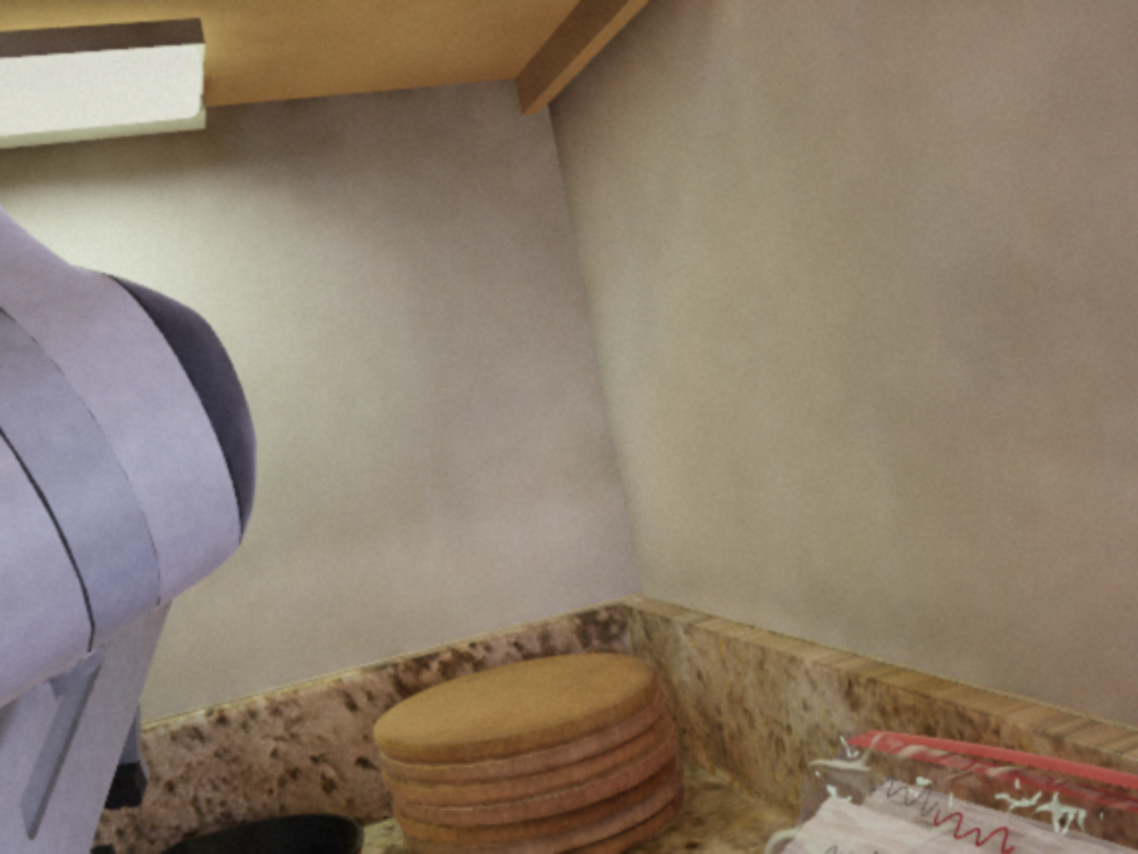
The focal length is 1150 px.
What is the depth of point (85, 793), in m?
0.412
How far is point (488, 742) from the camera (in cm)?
63.5
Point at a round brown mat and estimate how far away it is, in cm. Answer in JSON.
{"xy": [564, 708], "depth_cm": 66.9}
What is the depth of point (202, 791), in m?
0.748
